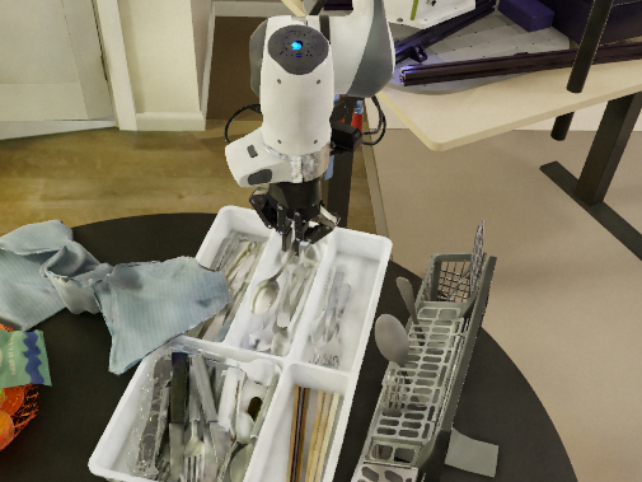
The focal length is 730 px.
### Report the depth value at the light blue towel located at [40, 254]. Answer in millimetres.
approximately 1184 millimetres

### Distance between the wrapped utensil located at [154, 388] and the point at [346, 178] please
Answer in millimetres.
approximately 916 millimetres

### Estimate how far from the lens the white cutlery tray located at [266, 475] is. Answer in millimetres.
approximately 927 millimetres

### Measured from the camera, is the point at [514, 327] farther than the grey dishwasher cutlery basket located at [444, 355]? Return a boolean.
true

### how far away is the metal spoon located at [387, 342] from the camera in this shot
Answer in millimetres.
approximately 889 millimetres

### Could you estimate how far the point at [346, 178] is from the camera (millimetres)?
approximately 1774 millimetres

### Compute the depth of the wrapped utensil located at [154, 388] in camera coordinates. Answer in millimetres.
approximately 974 millimetres

### Tell which is farther away: the point at [488, 230] or the point at [111, 377].
the point at [488, 230]

